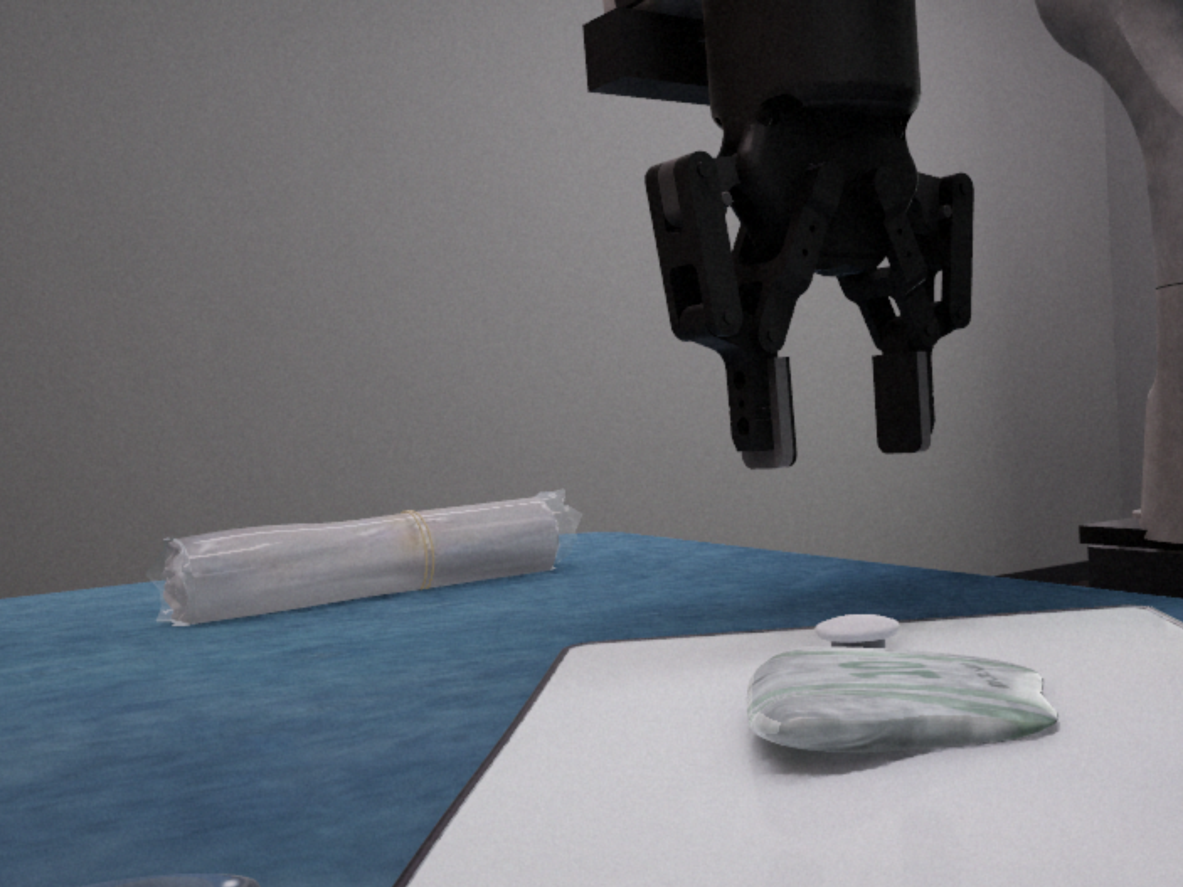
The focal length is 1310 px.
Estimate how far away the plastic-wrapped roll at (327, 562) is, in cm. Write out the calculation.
True size ≈ 23.0 cm
Edge pixels: (153, 584), (575, 533)
Apparent size = √((575 - 153)² + (584 - 533)²) = 425 px
Depth = focal length · true size / apparent size = 1310 · 23.0 / 425 = 70.9 cm
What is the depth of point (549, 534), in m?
0.774
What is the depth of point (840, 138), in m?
0.458
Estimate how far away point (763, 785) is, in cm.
30.8
